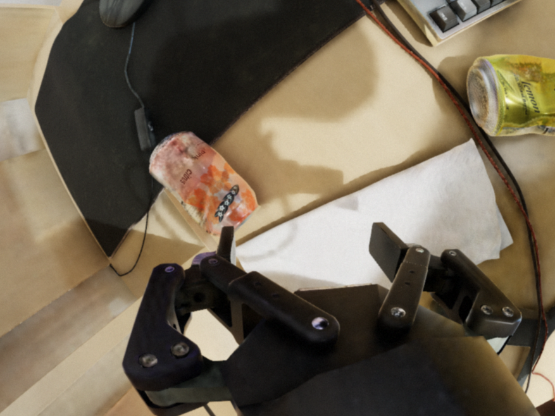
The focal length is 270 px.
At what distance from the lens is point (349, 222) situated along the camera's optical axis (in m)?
0.246

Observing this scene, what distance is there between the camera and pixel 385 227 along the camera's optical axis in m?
0.153

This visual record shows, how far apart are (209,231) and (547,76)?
1.117ft

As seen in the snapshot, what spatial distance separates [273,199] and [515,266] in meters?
0.293

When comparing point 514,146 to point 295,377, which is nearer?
point 295,377

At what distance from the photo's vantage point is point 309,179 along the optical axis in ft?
0.907

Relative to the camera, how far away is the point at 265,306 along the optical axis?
3.17 inches

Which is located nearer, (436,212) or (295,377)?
(295,377)

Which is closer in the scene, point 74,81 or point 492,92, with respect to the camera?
point 492,92

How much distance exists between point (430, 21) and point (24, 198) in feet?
2.121

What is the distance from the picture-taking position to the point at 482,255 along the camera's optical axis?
0.670ft

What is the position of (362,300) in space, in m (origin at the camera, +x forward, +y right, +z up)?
(0.091, 0.031, -0.033)

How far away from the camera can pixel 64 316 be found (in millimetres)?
349

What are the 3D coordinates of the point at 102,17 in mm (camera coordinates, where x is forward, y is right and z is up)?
(272, -257, 285)

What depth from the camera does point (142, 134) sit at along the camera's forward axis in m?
0.297

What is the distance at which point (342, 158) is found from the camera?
257 millimetres

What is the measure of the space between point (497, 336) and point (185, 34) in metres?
0.374

